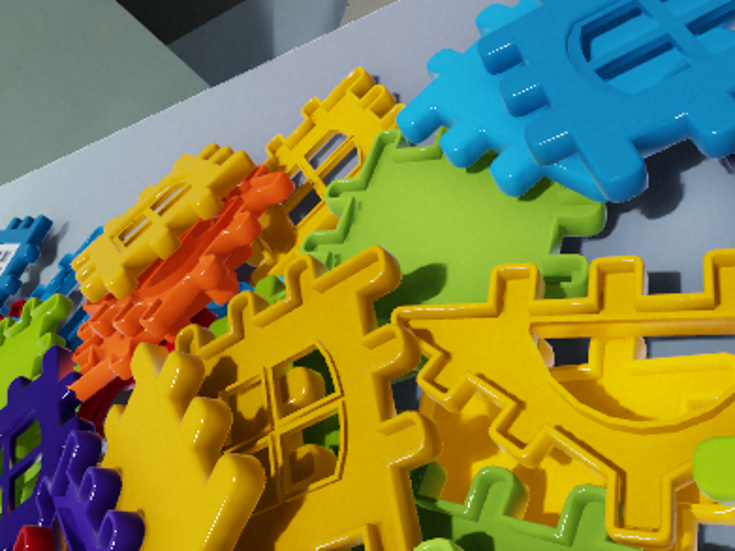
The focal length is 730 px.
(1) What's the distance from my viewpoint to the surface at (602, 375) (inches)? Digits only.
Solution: 4
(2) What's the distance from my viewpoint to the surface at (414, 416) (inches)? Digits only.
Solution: 4
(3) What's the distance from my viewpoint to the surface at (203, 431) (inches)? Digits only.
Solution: 4
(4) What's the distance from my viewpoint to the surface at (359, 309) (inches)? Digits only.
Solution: 4
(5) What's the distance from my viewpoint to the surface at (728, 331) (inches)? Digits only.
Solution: 4
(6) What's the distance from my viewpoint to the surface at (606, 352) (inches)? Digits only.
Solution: 4
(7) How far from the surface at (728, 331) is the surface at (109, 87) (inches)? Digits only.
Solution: 44
